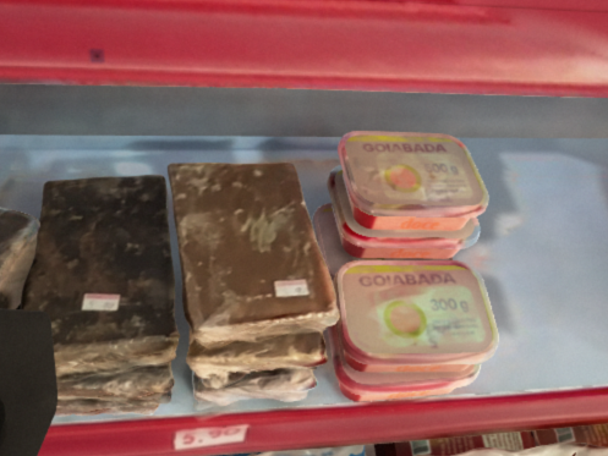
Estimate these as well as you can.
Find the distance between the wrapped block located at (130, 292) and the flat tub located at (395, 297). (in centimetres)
18.7 cm
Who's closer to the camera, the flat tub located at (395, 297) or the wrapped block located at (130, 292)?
The wrapped block
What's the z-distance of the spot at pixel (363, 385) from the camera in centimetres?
45.4 cm
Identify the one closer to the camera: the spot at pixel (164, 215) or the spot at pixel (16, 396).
The spot at pixel (16, 396)
